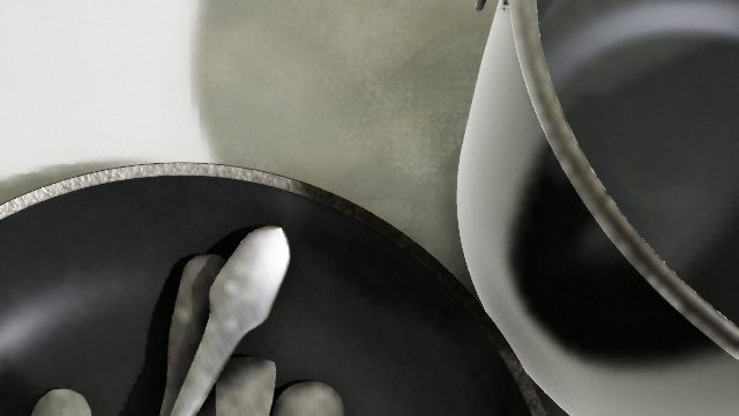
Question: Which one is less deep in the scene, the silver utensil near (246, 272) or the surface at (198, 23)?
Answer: The silver utensil near (246, 272).

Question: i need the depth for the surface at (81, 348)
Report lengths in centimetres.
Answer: 26.2 centimetres.

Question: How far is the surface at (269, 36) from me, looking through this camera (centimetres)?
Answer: 31.3 centimetres.

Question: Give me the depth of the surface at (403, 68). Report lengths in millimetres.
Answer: 312 millimetres.

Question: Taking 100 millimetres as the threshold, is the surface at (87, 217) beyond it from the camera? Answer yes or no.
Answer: Yes.

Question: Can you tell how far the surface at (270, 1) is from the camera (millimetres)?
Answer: 318 millimetres.

